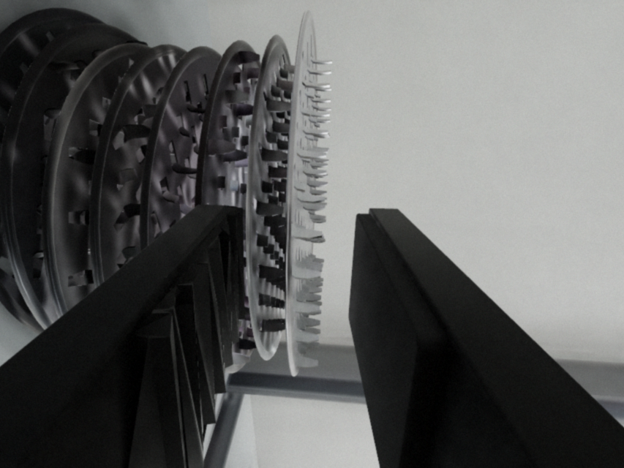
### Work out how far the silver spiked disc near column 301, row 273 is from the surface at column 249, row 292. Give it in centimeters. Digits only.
1.4

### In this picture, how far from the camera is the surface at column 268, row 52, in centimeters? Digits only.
9.7

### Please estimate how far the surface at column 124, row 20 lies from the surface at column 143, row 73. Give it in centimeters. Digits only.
7.0

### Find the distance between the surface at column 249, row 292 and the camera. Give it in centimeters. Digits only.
8.9

